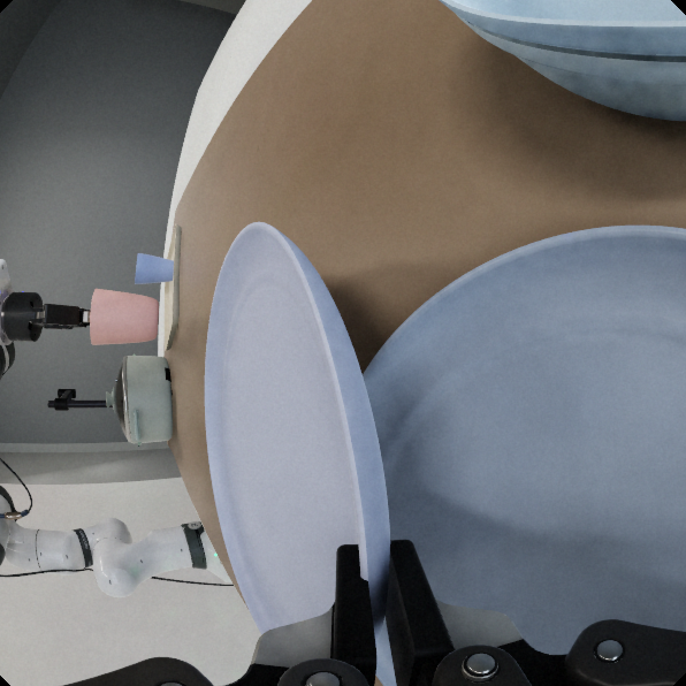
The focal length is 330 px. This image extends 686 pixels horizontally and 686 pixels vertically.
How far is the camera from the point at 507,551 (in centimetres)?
8.5

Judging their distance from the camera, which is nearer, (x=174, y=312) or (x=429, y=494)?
(x=429, y=494)

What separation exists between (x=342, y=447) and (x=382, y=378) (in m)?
0.045

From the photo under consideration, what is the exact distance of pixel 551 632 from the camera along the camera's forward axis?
0.208 ft

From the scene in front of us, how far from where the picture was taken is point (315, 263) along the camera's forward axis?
0.194 meters

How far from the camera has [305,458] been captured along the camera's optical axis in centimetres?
10.9

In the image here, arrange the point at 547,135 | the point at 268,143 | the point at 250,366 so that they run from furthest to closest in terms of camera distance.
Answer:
1. the point at 268,143
2. the point at 250,366
3. the point at 547,135

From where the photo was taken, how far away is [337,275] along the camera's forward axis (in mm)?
176

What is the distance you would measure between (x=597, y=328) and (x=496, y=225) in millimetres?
50

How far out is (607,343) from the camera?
0.067 meters

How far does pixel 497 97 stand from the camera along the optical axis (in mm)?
92

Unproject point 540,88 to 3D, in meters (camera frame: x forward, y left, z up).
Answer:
(0.077, -0.071, 0.091)

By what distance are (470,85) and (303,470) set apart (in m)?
0.168

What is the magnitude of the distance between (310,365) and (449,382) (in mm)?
48

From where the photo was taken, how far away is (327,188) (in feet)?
0.610

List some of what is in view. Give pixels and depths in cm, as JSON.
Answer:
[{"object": "blue cup", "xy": [145, 275], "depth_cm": 72.6}, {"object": "lavender-blue plate", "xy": [295, 372], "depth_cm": 11.6}, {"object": "light green pot", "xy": [140, 395], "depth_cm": 71.0}, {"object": "cream tray", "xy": [174, 319], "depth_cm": 66.4}, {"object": "glass pot lid", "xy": [116, 396], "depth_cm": 70.7}]

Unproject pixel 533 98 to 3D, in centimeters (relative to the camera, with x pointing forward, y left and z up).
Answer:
(8.0, -6.8, 8.7)

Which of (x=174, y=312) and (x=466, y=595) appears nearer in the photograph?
(x=466, y=595)
